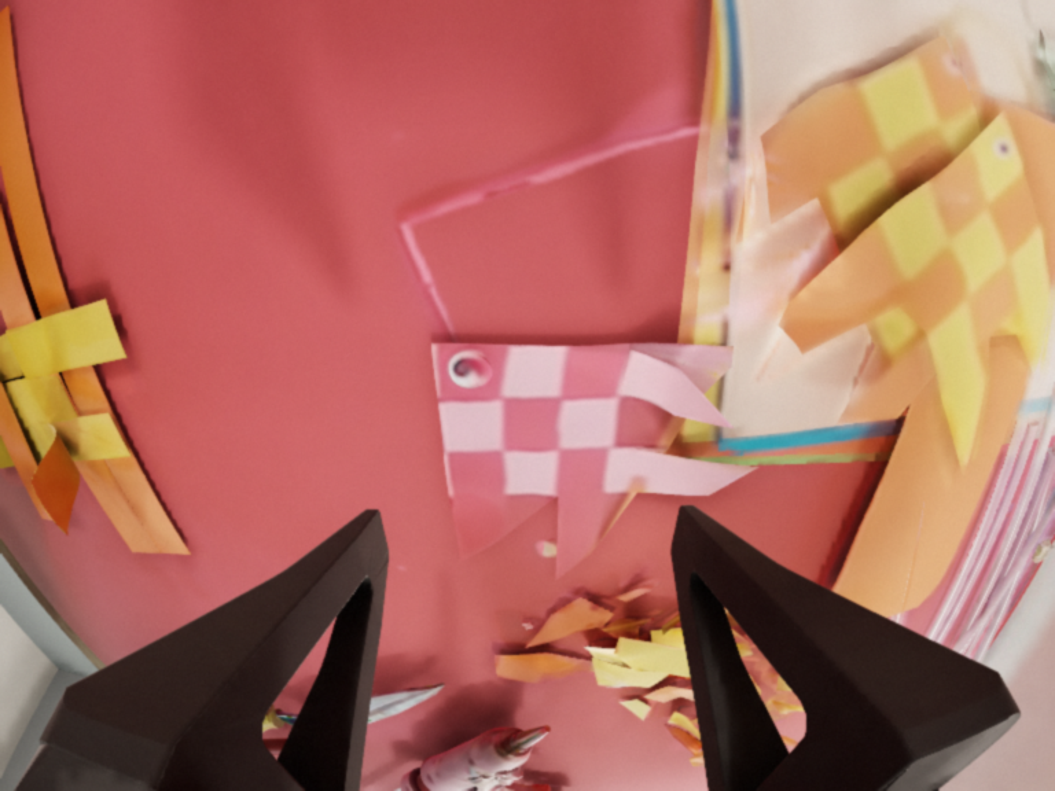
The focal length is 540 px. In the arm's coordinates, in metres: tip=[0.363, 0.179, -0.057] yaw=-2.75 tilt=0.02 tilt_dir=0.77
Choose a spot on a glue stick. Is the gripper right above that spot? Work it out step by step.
Glue stick: pixel (976, 628)
Going straight down, the gripper lands at: (530, 431)
Offset right in the image: about 0.243 m
Offset up in the image: about -0.129 m
Image right, in the arm's axes = (cos(yaw), sin(yaw)) = (cos(-2.75), sin(-2.75)) = (-0.924, -0.382)
Image up, in the arm's axes = (-sin(yaw), cos(yaw)) = (0.382, -0.924)
Move = offset right * image right + offset up * image up = 0.243 * (-0.924, -0.382) + (-0.129) * (0.382, -0.924) = (-0.274, 0.026) m
Target = tip + move = (0.363, 0.179) + (-0.274, 0.026) = (0.089, 0.205) m
Distance to move = sqrt((-0.274)^2 + 0.026^2) = 0.275 m
Lined up (within 0.02 m)? 0.275 >= 0.02, so no
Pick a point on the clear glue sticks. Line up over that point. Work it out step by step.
Clear glue sticks: pixel (1002, 474)
Going straight down, the gripper lands at: (530, 431)
Offset right in the image: about 0.194 m
Offset up in the image: about -0.025 m
Image right, in the arm's axes = (cos(yaw), sin(yaw)) = (cos(-2.75), sin(-2.75)) = (-0.924, -0.382)
Image up, in the arm's axes = (-sin(yaw), cos(yaw)) = (0.382, -0.924)
Move = offset right * image right + offset up * image up = 0.194 * (-0.924, -0.382) + (-0.025) * (0.382, -0.924) = (-0.189, -0.051) m
Target = tip + move = (0.363, 0.179) + (-0.189, -0.051) = (0.174, 0.128) m
Distance to move = sqrt((-0.189)^2 + (-0.051)^2) = 0.196 m
Lined up to begin with (within 0.02 m)? 0.196 >= 0.02, so no
